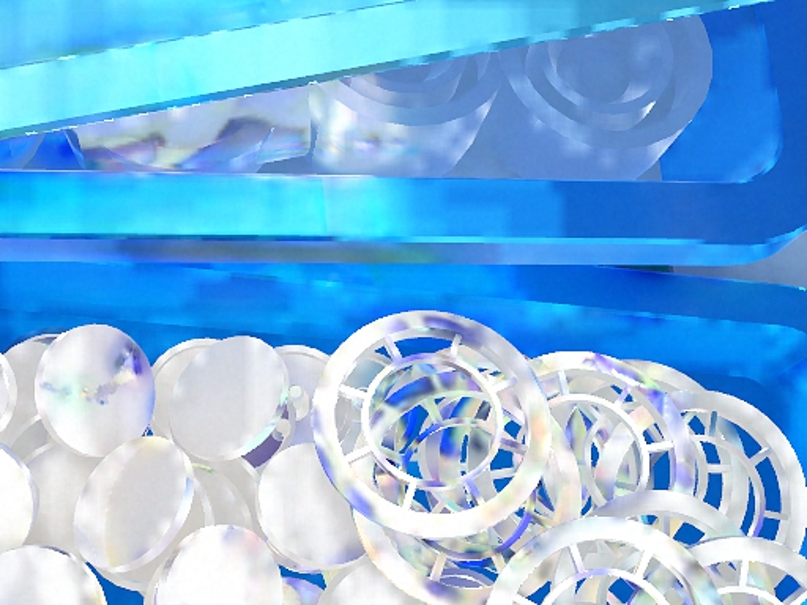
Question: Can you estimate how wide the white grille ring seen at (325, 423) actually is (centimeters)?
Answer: About 5.9 cm

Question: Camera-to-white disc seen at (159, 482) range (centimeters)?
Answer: About 25.5 cm

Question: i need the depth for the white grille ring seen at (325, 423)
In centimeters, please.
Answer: About 26.9 cm

